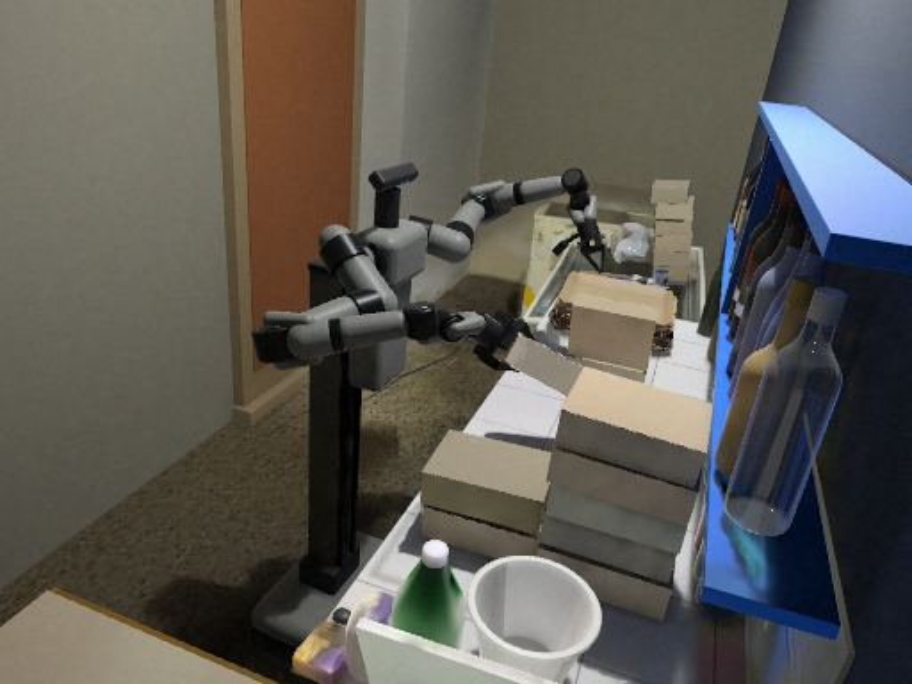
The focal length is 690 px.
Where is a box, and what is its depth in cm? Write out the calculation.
Pixel: (647, 415)
Opposite edges: (564, 403), (707, 447)
Span in pixels = sqrt((707 - 564)^2 + (447 - 403)^2) = 150 px
Physical span ≈ 21.8 cm
Depth = focal length * physical span / span in pixels = 690 * 21.8 / 150 = 100.3 cm
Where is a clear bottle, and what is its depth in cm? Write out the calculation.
Pixel: (782, 465)
Opposite edges: (751, 532), (832, 288)
Span in pixels = sqrt((832 - 751)^2 + (532 - 288)^2) = 257 px
Physical span ≈ 29.1 cm
Depth = focal length * physical span / span in pixels = 690 * 29.1 / 257 = 78.1 cm
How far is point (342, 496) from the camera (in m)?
1.961
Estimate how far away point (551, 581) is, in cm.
105.4
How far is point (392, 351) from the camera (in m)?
1.747
